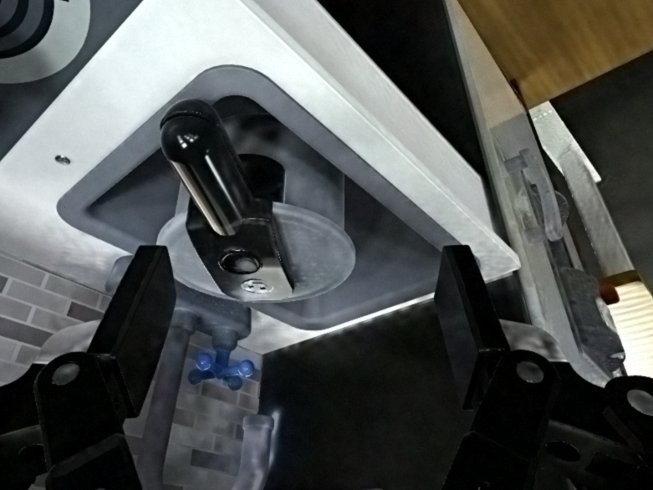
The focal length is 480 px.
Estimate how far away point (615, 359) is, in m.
0.438
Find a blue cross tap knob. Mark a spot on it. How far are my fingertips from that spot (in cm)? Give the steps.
Where the fingertips would meet: at (302, 251), depth ~ 14.4 cm
Blue cross tap knob: at (206, 362), depth ~ 36.6 cm
Ahead = object depth - fingertip depth = 36.6 - 14.4 = 22.2 cm
Right of the fingertips ~ -7.8 cm
Down from the fingertips ~ 10.5 cm
Total distance = sqrt(ahead**2 + right**2 + down**2) = sqrt(22.2**2 + (-7.8)**2 + 10.5**2) = 25.8 cm
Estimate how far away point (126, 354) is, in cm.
10.4
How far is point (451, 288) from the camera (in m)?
0.123
